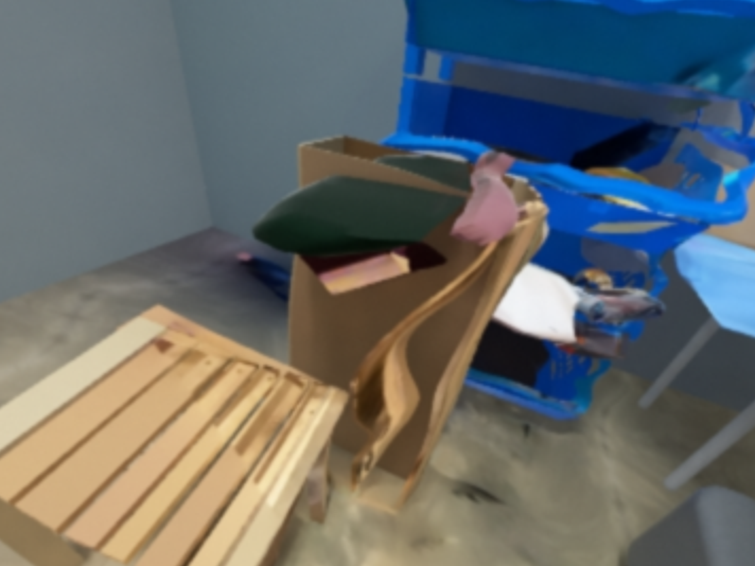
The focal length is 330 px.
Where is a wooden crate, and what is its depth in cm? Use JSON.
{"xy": [160, 350], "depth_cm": 48.0}
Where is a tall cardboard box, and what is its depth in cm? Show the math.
Position in the image: (444, 225)
Edge pixels: (252, 231), (476, 346)
Size in pixels = sqrt((476 - 252)^2 + (346 - 231)^2) = 252 px
Physical size ≈ 27.2 cm
Distance = focal length * physical size / size in pixels = 330 * 27.2 / 252 = 35.6 cm
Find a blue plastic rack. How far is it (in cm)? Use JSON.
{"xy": [730, 20], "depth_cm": 39.3}
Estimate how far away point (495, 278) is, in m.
0.34
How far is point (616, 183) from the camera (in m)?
0.50
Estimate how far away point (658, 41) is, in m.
0.43
